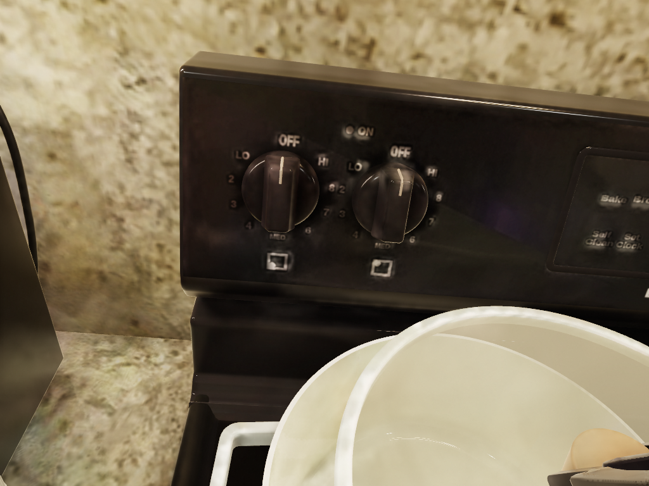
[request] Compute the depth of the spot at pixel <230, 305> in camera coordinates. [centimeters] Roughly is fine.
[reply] 41
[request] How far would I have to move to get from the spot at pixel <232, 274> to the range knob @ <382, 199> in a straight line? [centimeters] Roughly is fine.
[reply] 12
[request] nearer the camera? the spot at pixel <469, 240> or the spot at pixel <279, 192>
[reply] spot at pixel <279, 192>
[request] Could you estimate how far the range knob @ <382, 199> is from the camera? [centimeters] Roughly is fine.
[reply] 30
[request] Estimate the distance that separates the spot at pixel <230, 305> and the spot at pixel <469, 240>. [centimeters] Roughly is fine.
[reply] 20
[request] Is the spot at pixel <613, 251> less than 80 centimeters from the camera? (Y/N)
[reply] Y
